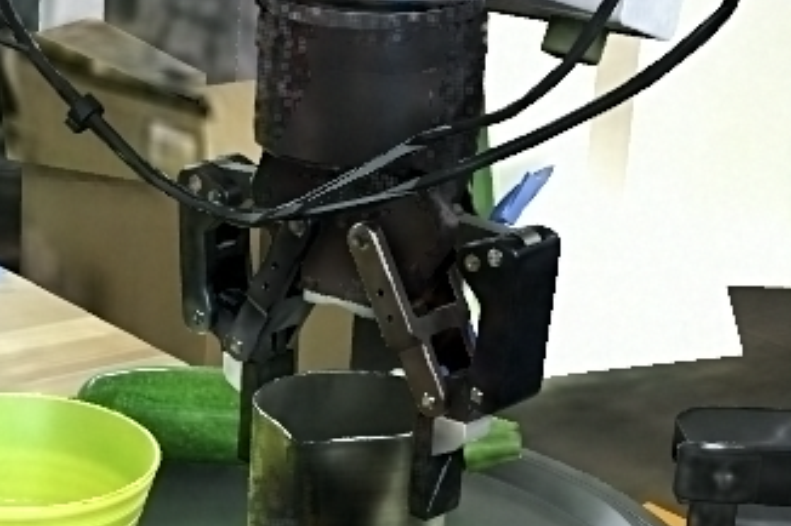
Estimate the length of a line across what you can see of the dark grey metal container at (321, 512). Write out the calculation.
True span ≈ 5.8 cm
Endpoints: (247, 512), (407, 512)
Span in the image = 407 − 247 = 160 px
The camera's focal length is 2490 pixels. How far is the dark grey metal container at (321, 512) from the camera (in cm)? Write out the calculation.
Depth = focal length × true span ÷ span in the image = 2490 × 5.8 ÷ 160 = 90.3 cm
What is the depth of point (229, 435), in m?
1.049
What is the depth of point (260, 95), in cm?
81.3
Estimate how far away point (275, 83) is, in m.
0.801
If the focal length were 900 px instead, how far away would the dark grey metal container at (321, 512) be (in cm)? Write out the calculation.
Depth = focal length × true span ÷ span in the image = 900 × 5.8 ÷ 160 = 32.6 cm
